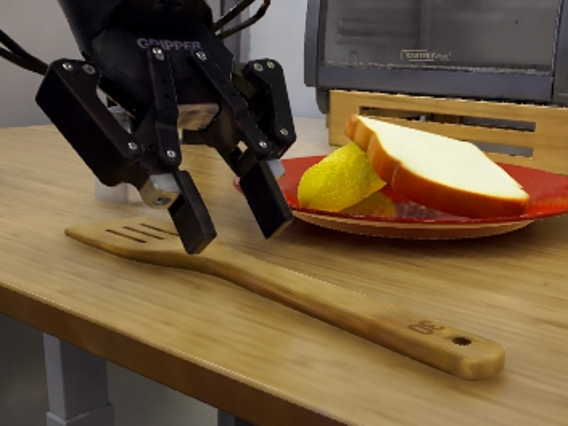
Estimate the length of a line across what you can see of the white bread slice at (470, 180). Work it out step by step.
Actual span ≈ 11.3 cm
Edges: (368, 156), (529, 195)
Span in pixels = √((529 − 368)² + (195 − 156)²) = 166 px
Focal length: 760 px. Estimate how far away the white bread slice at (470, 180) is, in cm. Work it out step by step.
Depth = focal length × actual span ÷ span in pixels = 760 × 11.3 ÷ 166 = 51.7 cm
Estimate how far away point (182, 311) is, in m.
0.348
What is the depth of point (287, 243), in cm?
46.8
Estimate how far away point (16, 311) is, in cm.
37.7
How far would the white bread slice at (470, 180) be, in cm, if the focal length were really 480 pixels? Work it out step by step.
Depth = focal length × actual span ÷ span in pixels = 480 × 11.3 ÷ 166 = 32.7 cm
